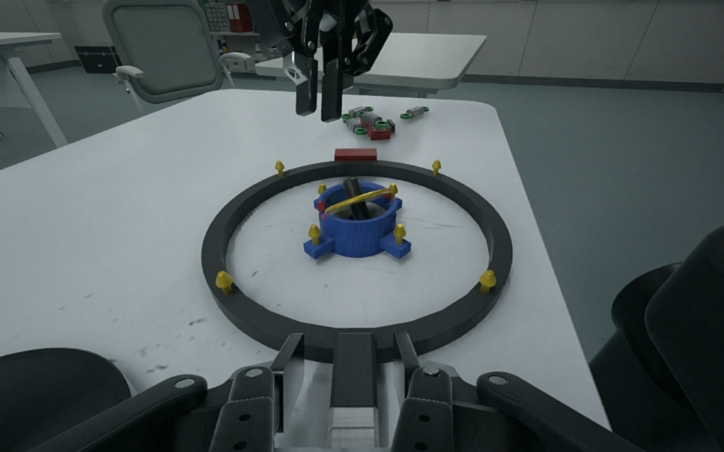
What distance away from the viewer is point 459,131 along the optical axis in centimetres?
45.5

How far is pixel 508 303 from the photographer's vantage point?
0.651 feet

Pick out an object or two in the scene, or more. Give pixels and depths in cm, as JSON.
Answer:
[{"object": "chair", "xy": [165, 56], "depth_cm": 145.8}, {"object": "diaphragm", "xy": [355, 192], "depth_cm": 22.9}, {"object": "ring", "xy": [372, 348], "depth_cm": 15.1}]

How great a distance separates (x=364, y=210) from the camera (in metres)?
0.230

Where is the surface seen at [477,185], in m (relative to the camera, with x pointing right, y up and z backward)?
(0.119, 0.042, -0.324)

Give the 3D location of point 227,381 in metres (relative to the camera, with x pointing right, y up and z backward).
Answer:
(-0.044, -0.051, -0.103)

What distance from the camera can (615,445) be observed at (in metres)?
0.065

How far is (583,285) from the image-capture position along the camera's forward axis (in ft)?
3.980

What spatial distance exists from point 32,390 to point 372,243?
0.184 m

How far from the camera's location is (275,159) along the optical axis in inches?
14.89

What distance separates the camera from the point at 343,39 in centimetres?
24.3

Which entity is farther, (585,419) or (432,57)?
(432,57)

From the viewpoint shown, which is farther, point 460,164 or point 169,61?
point 169,61

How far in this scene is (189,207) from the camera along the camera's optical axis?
29.2 cm

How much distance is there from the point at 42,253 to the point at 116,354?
14.0 centimetres

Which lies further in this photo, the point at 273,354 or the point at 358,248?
the point at 358,248

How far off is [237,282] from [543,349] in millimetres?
192

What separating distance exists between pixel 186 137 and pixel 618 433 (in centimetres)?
60.7
